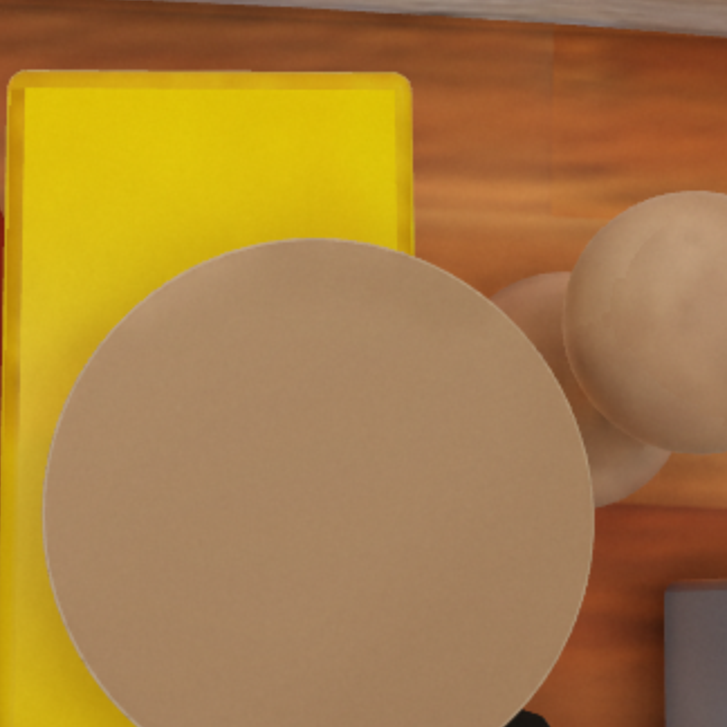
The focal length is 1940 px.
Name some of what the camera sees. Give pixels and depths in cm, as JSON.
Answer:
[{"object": "wooden cylinder", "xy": [252, 586], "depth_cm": 10.0}]

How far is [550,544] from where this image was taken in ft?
0.335

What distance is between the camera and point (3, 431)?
0.427ft

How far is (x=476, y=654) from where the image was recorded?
10.1 cm

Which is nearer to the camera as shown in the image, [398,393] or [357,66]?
[398,393]

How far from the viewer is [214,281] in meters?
0.101

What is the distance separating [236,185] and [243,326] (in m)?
0.033

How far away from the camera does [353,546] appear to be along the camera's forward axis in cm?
10.1

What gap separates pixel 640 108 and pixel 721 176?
1.1cm

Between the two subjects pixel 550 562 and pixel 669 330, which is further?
pixel 669 330

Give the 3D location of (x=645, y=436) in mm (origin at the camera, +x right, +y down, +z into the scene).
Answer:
(21, 5, 149)

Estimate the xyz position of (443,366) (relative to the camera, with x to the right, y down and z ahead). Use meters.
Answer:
(0.004, 0.000, 0.102)

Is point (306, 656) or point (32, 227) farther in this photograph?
point (32, 227)

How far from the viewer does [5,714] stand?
12.8 centimetres

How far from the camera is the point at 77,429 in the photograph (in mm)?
100

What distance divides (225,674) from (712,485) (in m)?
0.111

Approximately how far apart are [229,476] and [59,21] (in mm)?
112

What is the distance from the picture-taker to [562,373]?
17.1 centimetres
